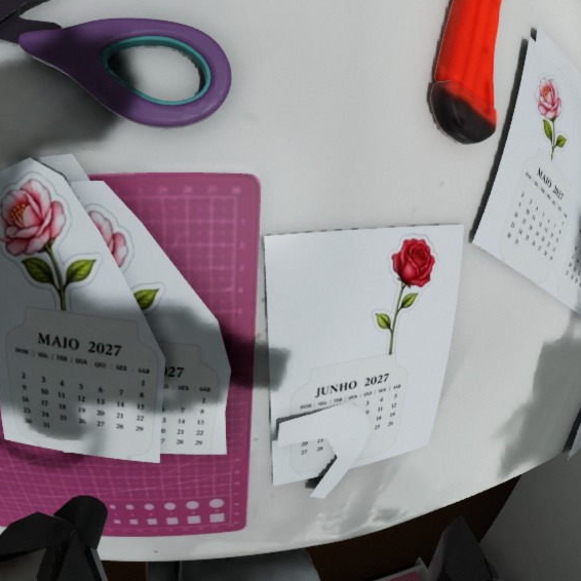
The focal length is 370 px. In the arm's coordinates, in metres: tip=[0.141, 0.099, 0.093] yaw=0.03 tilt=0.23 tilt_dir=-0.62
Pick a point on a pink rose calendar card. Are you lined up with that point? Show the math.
Pink rose calendar card: pixel (63, 344)
Spot straight below the gripper: (230, 380)
Error right in the image: about -0.075 m
Error up in the image: about 0.029 m
Image right, in the arm's axes = (cos(yaw), sin(yaw)) = (cos(0.03), sin(0.03)) = (1.000, 0.030)
Image up, in the arm's axes = (-sin(yaw), cos(yaw)) = (-0.030, 1.000)
Move = error right * image right + error up * image up = -0.075 * (1.000, 0.030) + 0.029 * (-0.030, 1.000) = (-0.076, 0.027) m
New position = tip + move = (0.141, 0.099) + (-0.076, 0.027) = (0.065, 0.126) m
Distance to move = sqrt((-0.076)^2 + 0.027^2) = 0.081 m
Lined up (within 0.02 m)? 0.081 >= 0.02, so no
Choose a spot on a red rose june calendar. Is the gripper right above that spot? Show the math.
Red rose june calendar: pixel (348, 348)
Spot straight below the gripper: (230, 380)
Error right in the image: about 0.060 m
Error up in the image: about 0.012 m
Image right, in the arm's axes = (cos(yaw), sin(yaw)) = (cos(0.03), sin(0.03)) = (1.000, 0.030)
Image up, in the arm's axes = (-sin(yaw), cos(yaw)) = (-0.030, 1.000)
Move = error right * image right + error up * image up = 0.060 * (1.000, 0.030) + 0.012 * (-0.030, 1.000) = (0.060, 0.014) m
New position = tip + move = (0.141, 0.099) + (0.060, 0.014) = (0.201, 0.113) m
Distance to move = sqrt(0.060^2 + 0.014^2) = 0.062 m
Lined up (within 0.02 m)? 0.062 >= 0.02, so no
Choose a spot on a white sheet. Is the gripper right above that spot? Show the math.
White sheet: pixel (575, 172)
Spot straight below the gripper: (230, 380)
Error right in the image: about 0.243 m
Error up in the image: about 0.120 m
Image right, in the arm's axes = (cos(yaw), sin(yaw)) = (cos(0.03), sin(0.03)) = (1.000, 0.030)
Image up, in the arm's axes = (-sin(yaw), cos(yaw)) = (-0.030, 1.000)
Move = error right * image right + error up * image up = 0.243 * (1.000, 0.030) + 0.120 * (-0.030, 1.000) = (0.239, 0.127) m
New position = tip + move = (0.141, 0.099) + (0.239, 0.127) = (0.380, 0.226) m
Distance to move = sqrt(0.239^2 + 0.127^2) = 0.271 m
Lined up (within 0.02 m)? 0.271 >= 0.02, so no
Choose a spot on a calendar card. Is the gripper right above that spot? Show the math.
Calendar card: pixel (198, 395)
Spot straight below the gripper: (230, 380)
Error right in the image: about -0.017 m
Error up in the image: about -0.002 m
Image right, in the arm's axes = (cos(yaw), sin(yaw)) = (cos(0.03), sin(0.03)) = (1.000, 0.030)
Image up, in the arm's axes = (-sin(yaw), cos(yaw)) = (-0.030, 1.000)
Move = error right * image right + error up * image up = -0.017 * (1.000, 0.030) + (-0.002) * (-0.030, 1.000) = (-0.017, -0.003) m
New position = tip + move = (0.141, 0.099) + (-0.017, -0.003) = (0.124, 0.096) m
Distance to move = sqrt((-0.017)^2 + (-0.003)^2) = 0.017 m
Lined up (within 0.02 m)? 0.017 < 0.02, so yes
